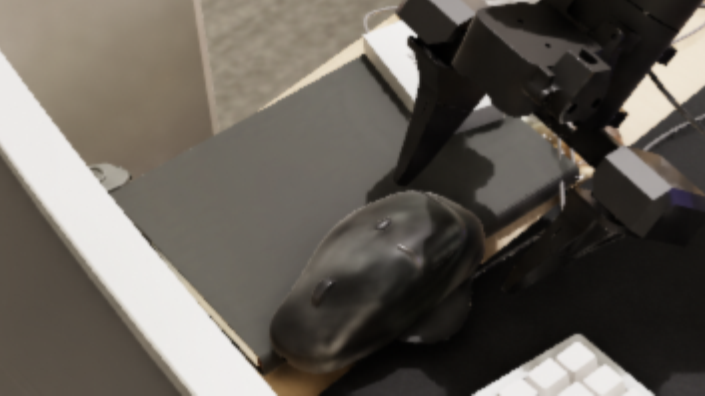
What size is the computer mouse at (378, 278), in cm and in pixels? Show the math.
Real size ≈ 11.2 cm
Opposite edges: (280, 305), (485, 249)
Size in the image = sqrt((485 - 280)^2 + (305 - 249)^2) = 213 px
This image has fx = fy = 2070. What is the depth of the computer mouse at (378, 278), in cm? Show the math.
Depth = focal length * real size / size in the image = 2070 * 11.2 / 213 = 108.8 cm
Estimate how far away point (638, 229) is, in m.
0.99
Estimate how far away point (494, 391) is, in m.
1.00
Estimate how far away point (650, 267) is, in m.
1.08
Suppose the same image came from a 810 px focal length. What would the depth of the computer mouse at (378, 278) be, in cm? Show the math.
Depth = focal length * real size / size in the image = 810 * 11.2 / 213 = 42.6 cm
